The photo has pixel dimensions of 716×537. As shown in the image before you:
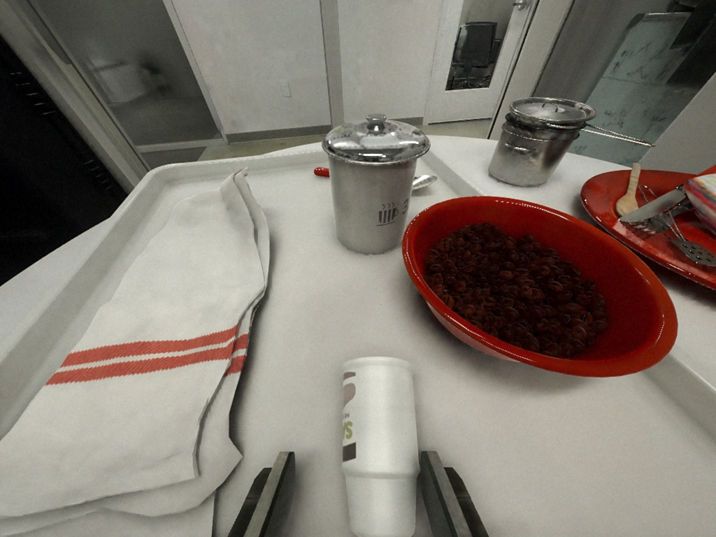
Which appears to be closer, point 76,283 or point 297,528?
point 297,528

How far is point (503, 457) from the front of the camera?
13.0cm

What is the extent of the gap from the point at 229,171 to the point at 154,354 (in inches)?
12.00

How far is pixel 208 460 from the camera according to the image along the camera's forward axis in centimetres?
12.1

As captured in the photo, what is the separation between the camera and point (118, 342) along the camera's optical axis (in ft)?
0.57

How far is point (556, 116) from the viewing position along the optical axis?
288 mm

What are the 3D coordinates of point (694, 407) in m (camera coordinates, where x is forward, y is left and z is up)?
(0.136, -0.201, -0.083)

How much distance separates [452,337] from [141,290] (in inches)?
10.98

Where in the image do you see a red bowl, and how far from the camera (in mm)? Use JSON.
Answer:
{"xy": [649, 333], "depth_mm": 124}

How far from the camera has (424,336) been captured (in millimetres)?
181

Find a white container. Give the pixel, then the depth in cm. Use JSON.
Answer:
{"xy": [373, 417], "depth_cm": 11.1}

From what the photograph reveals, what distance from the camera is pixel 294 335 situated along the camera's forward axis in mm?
184

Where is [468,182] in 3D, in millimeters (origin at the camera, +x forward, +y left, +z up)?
(300, -145, 113)

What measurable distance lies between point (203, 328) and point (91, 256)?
156 mm

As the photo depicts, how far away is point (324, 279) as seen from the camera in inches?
8.77

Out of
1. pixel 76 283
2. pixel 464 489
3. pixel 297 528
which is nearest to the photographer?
pixel 464 489

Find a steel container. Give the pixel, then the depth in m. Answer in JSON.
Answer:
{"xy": [513, 159], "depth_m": 0.324}

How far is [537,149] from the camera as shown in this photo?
11.92 inches

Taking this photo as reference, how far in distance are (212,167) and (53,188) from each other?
1079 mm

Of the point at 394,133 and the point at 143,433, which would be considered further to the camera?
the point at 394,133
